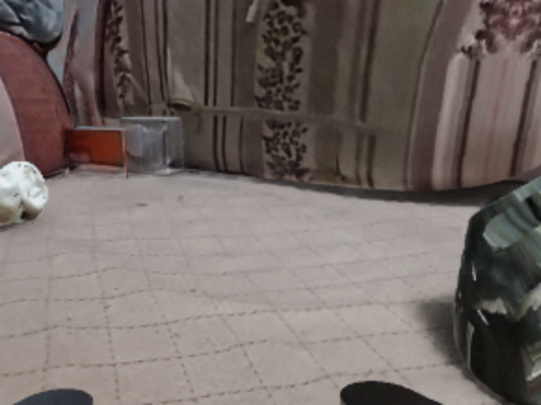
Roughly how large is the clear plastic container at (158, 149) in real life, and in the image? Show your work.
Actual size ≈ 15.5 cm
Opposite edges: (67, 150), (182, 145)
Size in pixels = √((182 − 67)² + (150 − 145)²) = 115 px
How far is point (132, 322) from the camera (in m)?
0.303
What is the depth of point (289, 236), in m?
0.435
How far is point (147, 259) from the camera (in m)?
0.383
